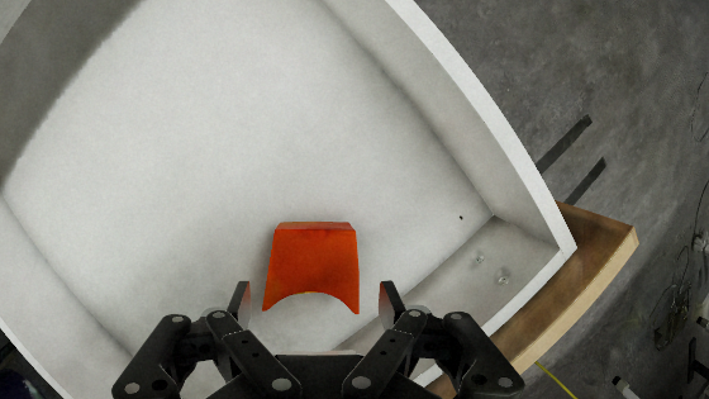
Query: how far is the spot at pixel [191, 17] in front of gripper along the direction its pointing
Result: Around 8.3 centimetres.
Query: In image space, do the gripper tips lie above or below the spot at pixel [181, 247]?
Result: Below.
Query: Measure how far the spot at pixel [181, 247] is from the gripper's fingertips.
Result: Around 14.0 centimetres.
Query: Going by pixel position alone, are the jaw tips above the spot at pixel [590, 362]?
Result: Yes.
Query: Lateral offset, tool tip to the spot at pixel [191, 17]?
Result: 10.0 centimetres to the left.
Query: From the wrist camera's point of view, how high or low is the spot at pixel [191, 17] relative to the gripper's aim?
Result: 18.9 centimetres up.
